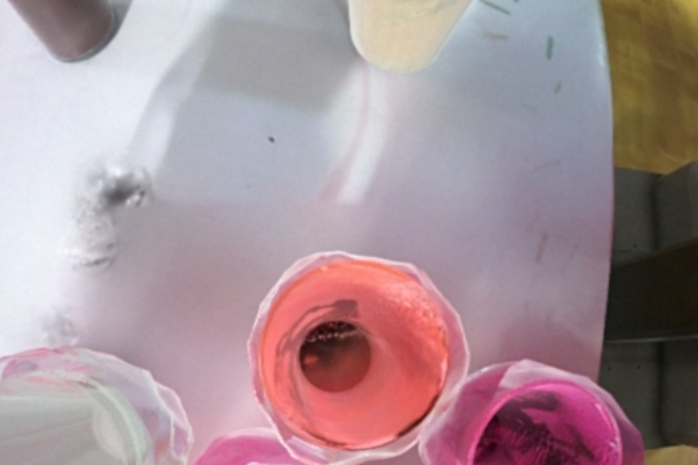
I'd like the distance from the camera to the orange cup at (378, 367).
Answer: That's 28.8 cm.
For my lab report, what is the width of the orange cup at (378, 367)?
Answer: I'd put it at 9.6 cm.
